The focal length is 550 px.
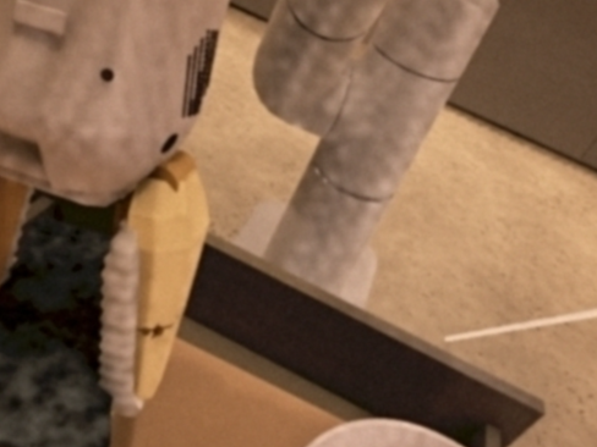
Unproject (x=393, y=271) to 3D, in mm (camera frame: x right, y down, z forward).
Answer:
(329, 172, 1977)

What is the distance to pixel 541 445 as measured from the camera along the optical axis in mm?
1586

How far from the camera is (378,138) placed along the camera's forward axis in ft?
2.74

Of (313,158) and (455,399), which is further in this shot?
(313,158)

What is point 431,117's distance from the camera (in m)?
0.83

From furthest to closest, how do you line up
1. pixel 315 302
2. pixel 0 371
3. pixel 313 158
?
pixel 313 158
pixel 315 302
pixel 0 371

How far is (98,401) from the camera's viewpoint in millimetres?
193

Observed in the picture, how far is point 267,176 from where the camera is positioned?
85.47 inches

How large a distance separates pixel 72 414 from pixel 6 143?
96 mm

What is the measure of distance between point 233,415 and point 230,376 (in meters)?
0.02

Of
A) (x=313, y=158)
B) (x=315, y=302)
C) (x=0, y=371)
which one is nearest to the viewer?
(x=0, y=371)

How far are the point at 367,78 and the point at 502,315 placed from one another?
4.746 feet

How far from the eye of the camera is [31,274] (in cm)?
22.5

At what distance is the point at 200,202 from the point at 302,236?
781mm

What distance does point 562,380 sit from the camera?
1.84 metres

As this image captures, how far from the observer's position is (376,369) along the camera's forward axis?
0.59m

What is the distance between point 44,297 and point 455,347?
1.71 m

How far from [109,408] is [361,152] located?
702mm

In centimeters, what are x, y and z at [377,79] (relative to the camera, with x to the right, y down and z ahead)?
(11.0, -20.4, 80.1)

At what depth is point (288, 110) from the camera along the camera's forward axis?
31.89 inches

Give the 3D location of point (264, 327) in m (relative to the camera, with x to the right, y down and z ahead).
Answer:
(-0.039, 0.116, 0.609)

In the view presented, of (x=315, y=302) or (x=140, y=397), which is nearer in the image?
(x=140, y=397)
